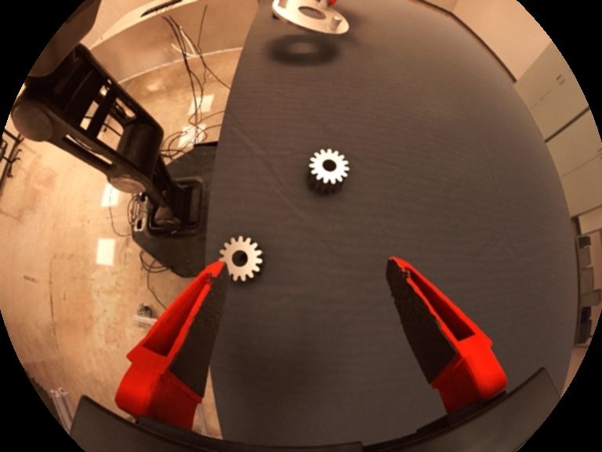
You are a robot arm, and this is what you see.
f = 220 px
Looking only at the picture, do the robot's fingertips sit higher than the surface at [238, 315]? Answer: Yes.
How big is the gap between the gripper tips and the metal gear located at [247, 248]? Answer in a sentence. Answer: Distance is 10.3 cm.
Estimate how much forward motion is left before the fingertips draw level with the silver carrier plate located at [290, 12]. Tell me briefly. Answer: Roughly 27.2 cm.
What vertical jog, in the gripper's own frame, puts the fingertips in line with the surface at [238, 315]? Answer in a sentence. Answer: The up/down offset of the surface at [238, 315] from the tool axis, in the gripper's frame, is 11.0 cm down.
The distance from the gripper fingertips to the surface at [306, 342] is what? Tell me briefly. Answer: 13.6 cm away.
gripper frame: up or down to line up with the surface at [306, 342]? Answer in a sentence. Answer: In the end effector's frame, pointing straight at the surface at [306, 342] requires the gripper to move down.
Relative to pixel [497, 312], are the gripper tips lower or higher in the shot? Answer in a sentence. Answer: In the shot, the gripper tips appear higher than pixel [497, 312].
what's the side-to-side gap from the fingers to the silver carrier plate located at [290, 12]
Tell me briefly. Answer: 1.5 cm to the left.
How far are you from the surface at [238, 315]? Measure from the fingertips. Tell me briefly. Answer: Estimated at 13.9 cm.
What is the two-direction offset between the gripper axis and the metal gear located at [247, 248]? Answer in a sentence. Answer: In the gripper frame, pointing the fingers straight at the metal gear located at [247, 248] calls for a shift of 5.1 cm to the left and 4.3 cm down.
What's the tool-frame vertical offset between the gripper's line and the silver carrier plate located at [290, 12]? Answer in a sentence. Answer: The silver carrier plate located at [290, 12] is 26.3 cm up.
